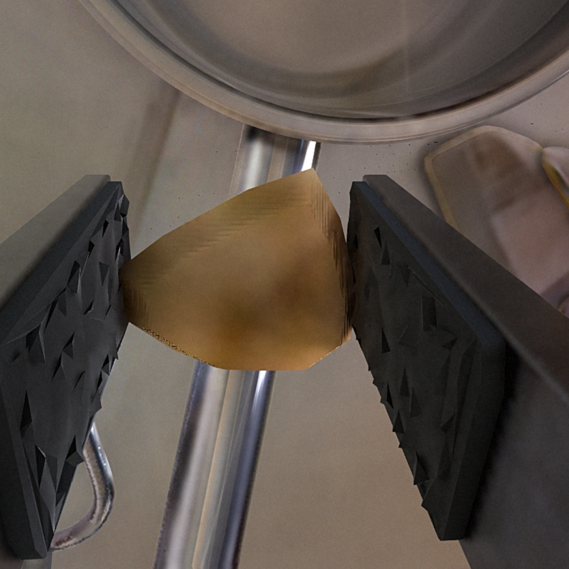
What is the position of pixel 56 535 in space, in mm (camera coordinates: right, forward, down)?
(-77, 182, 85)

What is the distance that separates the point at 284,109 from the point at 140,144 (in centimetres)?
9.5

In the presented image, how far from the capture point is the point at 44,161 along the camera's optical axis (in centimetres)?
20.8

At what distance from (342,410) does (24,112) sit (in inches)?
7.18

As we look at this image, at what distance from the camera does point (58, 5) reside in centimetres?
19.3

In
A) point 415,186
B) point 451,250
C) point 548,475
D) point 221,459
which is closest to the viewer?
point 548,475

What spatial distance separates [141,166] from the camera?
8.37 inches

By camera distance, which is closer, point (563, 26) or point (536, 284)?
point (563, 26)

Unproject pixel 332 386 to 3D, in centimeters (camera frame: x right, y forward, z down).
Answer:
(2.2, 25.1, 4.7)

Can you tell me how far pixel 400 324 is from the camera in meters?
0.063

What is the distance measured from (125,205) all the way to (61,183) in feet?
0.475

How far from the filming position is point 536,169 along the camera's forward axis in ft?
0.735

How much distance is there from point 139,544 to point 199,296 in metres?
0.236

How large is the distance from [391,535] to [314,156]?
0.215 m

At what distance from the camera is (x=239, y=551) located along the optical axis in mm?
149

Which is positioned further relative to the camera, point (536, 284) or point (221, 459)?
point (536, 284)

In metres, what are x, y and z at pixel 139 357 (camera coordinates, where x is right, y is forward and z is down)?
(-0.063, 0.236, 0.032)

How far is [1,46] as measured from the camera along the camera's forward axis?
0.640 feet

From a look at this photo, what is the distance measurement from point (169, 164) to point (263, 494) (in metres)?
0.162

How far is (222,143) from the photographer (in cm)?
21.3

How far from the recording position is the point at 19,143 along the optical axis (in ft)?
0.674

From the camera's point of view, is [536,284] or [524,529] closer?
[524,529]

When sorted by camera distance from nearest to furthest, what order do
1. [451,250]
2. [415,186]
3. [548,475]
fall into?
[548,475] < [451,250] < [415,186]
